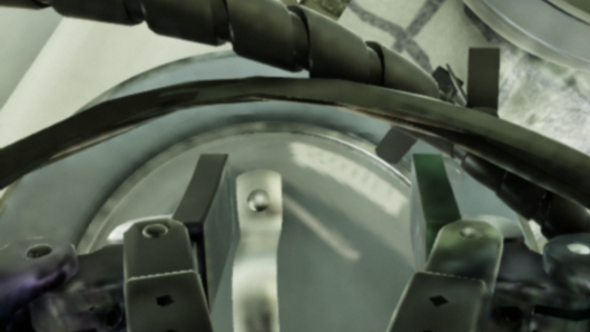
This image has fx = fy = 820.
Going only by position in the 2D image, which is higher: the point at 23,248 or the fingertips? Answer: The fingertips.
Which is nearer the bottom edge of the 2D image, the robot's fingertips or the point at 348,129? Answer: The robot's fingertips.
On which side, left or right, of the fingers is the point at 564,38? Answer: right
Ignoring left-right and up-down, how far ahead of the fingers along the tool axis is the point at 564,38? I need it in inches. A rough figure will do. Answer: 4
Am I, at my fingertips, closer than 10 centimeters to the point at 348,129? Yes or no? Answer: No.
